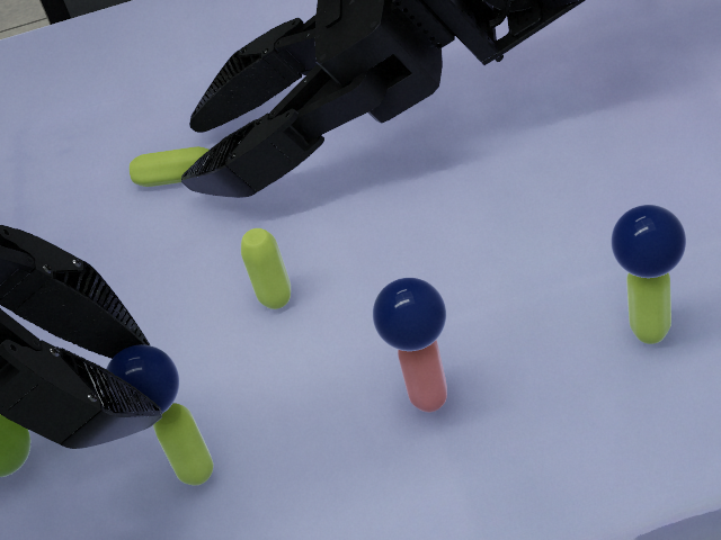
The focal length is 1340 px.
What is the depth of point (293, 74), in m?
0.811
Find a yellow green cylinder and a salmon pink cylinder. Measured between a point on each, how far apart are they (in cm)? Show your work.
Yellow green cylinder: at (188, 467), depth ≈ 65.6 cm
Salmon pink cylinder: at (412, 363), depth ≈ 64.4 cm
Gap across the image ≈ 12.1 cm
Depth gap = 65.6 − 64.4 = 1.2 cm
Distance = √(gap across the image² + depth gap²) = √(12.1² + 1.2²) = 12.2 cm
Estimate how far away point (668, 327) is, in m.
0.674
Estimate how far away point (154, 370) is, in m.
0.607
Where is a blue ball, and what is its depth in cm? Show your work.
Pixel: (410, 309)
Edges: (373, 314), (445, 314)
Span in pixels = 445 − 373 = 72 px
Real span ≈ 3.4 cm
Depth = focal length × real span ÷ span in pixels = 1340 × 3.4 ÷ 72 = 63.3 cm
